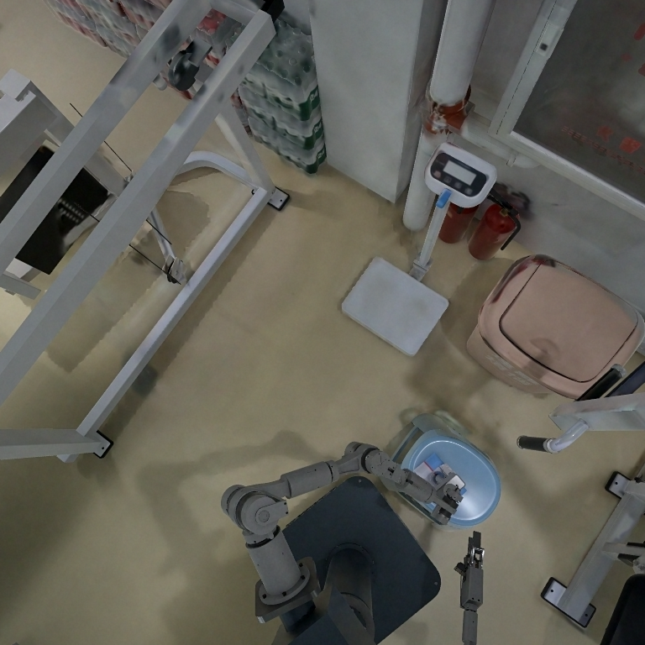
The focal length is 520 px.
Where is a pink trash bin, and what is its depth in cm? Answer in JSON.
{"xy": [544, 350], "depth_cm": 175.9}
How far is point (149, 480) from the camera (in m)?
2.337
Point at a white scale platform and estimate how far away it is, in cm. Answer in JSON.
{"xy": [406, 304], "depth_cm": 231.4}
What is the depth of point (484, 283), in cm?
240.6
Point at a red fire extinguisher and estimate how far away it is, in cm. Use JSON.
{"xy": [503, 225], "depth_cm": 206.3}
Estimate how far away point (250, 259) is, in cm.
251.7
